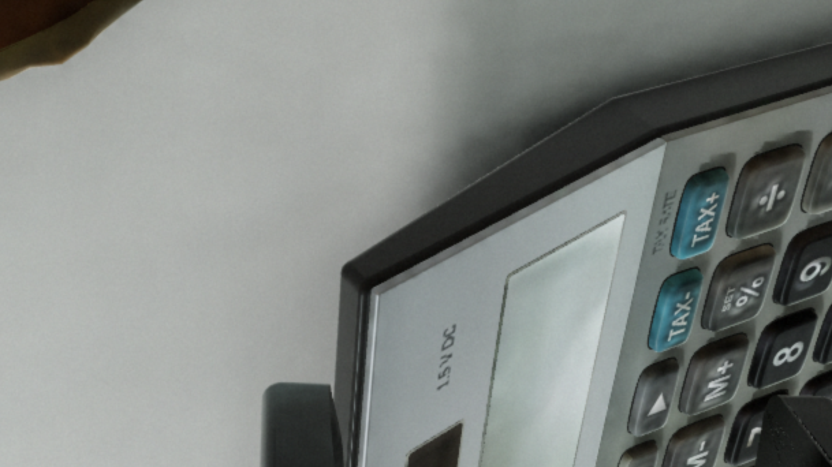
Q1. Gripper needs to face point (101, 217). What's the shift across and up/down (centimetres)? Round it. Use a full sentence.
A1. In the wrist camera view, aligning the jaws with point (101, 217) takes a move of 5 cm to the left and 2 cm up.

Q2. Give the along-axis distance from the fingertip plane to point (101, 217). Measure in centimetres. Round it. Use a full sentence.
A2. The approach depth from the fingertips to point (101, 217) is about 4 cm.

